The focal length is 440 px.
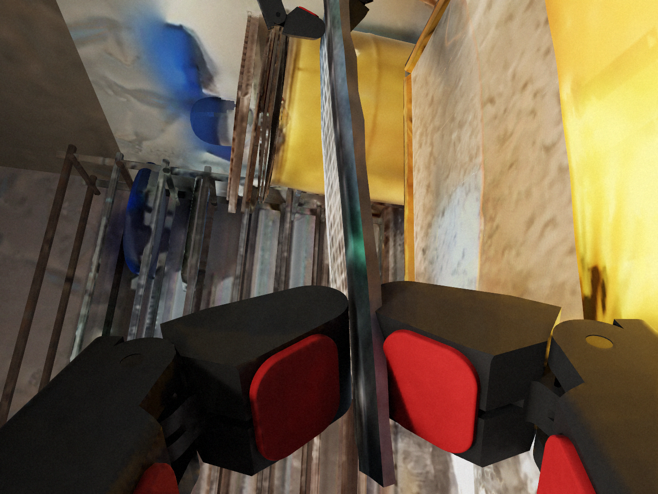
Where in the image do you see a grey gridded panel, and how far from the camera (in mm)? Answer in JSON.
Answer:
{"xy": [342, 118], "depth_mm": 149}

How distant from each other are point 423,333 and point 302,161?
4.560 ft

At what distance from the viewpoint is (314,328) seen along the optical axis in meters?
0.125

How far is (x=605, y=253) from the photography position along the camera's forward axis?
29.5 cm

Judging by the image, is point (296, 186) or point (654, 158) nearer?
point (654, 158)

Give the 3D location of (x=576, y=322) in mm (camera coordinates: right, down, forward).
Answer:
(67, 20, 118)

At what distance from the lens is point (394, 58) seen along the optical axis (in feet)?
4.688

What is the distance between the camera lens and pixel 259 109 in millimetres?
1354

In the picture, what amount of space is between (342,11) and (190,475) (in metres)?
0.162

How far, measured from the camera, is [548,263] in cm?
35.9

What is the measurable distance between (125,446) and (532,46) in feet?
1.531

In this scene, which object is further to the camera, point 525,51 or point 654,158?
point 525,51

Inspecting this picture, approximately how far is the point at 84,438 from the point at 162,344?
0.107 ft

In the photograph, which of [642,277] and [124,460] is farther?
[642,277]

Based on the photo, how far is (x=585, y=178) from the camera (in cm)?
32.3

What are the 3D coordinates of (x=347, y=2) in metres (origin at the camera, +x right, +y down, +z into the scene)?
(0.007, -0.093, 0.166)

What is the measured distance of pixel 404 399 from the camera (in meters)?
0.131

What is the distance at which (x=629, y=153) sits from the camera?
28.5 cm
